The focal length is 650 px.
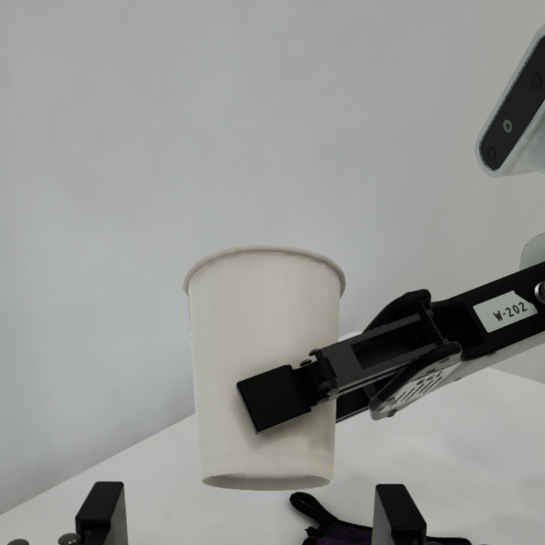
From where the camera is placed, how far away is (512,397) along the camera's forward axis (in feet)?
2.350

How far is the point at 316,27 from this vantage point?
0.717 m

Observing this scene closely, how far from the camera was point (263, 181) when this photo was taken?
700mm

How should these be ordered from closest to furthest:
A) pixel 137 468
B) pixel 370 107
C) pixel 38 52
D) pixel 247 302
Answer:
pixel 247 302 → pixel 38 52 → pixel 137 468 → pixel 370 107

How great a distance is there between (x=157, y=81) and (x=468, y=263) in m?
0.806

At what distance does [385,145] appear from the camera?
0.886 m

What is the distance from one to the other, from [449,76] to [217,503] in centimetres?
72.9

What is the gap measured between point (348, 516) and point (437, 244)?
2.141ft

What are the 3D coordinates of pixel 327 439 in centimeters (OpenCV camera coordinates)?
(2.0, 6.1, 23.7)

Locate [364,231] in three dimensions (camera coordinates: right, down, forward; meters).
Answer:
(0.123, -0.055, 0.890)

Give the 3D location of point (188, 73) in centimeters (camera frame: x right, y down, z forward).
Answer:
(-7.5, -17.6, 58.7)

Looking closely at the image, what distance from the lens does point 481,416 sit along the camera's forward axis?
0.674 metres

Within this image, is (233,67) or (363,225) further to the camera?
(363,225)

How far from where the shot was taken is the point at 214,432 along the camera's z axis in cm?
23.2

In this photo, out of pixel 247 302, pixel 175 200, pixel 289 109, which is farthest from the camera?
pixel 289 109

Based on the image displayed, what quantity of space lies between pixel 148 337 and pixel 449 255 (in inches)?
26.49

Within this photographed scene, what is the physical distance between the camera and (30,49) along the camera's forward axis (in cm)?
46.6

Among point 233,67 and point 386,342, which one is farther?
point 233,67

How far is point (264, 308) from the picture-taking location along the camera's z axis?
0.241m

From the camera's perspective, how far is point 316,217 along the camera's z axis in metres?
0.793

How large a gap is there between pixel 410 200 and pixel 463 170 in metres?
0.177

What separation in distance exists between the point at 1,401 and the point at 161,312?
6.80 inches

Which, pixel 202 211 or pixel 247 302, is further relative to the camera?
pixel 202 211
